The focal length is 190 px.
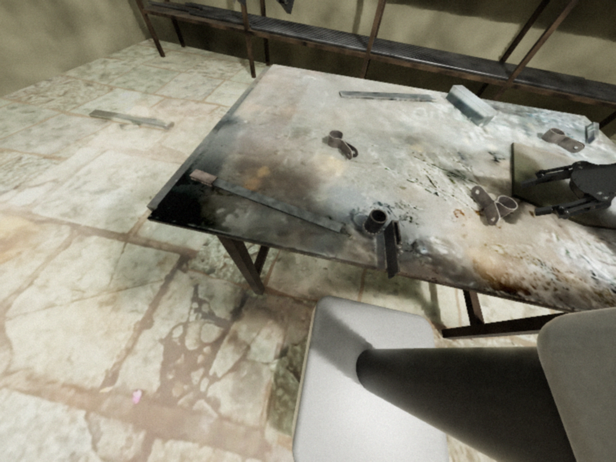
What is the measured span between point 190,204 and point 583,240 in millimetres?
771

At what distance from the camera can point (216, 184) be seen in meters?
0.39

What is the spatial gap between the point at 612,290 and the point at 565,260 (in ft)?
0.23

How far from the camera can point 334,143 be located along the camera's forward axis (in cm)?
47.4

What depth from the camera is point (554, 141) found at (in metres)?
0.56

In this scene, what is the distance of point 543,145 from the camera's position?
556 mm

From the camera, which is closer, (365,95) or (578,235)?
(578,235)

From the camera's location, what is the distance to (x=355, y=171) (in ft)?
1.46

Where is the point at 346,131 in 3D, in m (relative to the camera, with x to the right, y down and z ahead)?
(0.104, -0.272, 0.528)

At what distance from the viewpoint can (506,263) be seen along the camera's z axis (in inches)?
13.56

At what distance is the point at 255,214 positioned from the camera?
1.195 feet

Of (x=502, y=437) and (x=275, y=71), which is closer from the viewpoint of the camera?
(x=502, y=437)

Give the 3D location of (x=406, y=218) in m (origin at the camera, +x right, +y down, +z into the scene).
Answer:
(0.194, -0.025, 0.383)

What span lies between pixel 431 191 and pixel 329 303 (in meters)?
0.56

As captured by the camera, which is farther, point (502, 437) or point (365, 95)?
point (365, 95)

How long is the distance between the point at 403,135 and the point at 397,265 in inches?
16.62

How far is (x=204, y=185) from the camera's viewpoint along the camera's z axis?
0.39m

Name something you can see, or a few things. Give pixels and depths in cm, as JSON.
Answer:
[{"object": "upright pipe jig", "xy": [391, 244], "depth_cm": 32.3}, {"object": "grey steel block", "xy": [476, 106], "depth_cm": 58.2}, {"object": "grey steel ring clamp", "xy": [505, 208], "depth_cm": 38.2}]
